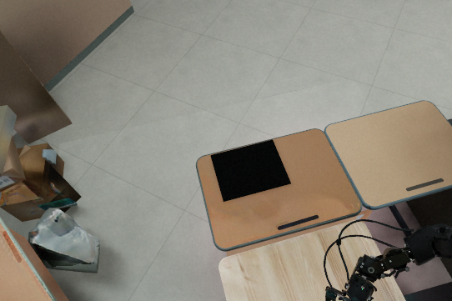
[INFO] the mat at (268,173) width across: 1.0 ft
